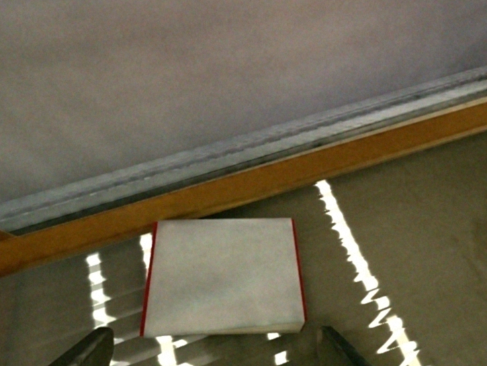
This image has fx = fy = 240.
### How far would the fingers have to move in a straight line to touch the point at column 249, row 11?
17.9cm

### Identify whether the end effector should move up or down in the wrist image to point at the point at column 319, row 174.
Up

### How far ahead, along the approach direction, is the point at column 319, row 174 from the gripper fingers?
2.6cm

